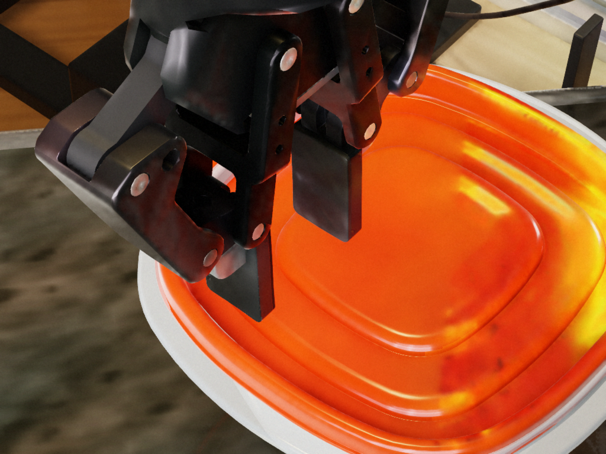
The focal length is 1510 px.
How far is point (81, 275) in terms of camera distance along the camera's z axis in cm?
61.6

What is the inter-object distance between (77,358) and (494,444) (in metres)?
0.198

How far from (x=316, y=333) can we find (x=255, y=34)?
161mm

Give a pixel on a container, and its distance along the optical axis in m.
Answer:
(203, 375), 0.483 m

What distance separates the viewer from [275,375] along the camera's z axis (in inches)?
18.58

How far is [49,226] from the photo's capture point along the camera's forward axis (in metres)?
0.632

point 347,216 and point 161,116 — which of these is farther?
point 347,216

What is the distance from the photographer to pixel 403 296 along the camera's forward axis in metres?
0.493

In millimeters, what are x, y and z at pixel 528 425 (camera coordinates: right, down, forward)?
(69, 60, 460)

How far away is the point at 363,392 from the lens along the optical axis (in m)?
0.477

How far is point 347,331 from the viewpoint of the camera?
0.490 meters

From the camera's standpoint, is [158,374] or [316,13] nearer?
[316,13]

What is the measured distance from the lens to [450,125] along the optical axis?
0.556 meters

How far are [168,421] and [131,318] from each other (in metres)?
0.051

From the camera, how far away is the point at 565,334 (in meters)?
0.494

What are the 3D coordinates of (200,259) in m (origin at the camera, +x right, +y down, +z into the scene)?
(-0.026, 0.008, 0.379)

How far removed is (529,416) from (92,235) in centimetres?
23.7

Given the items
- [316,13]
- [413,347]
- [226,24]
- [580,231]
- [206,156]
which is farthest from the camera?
[580,231]
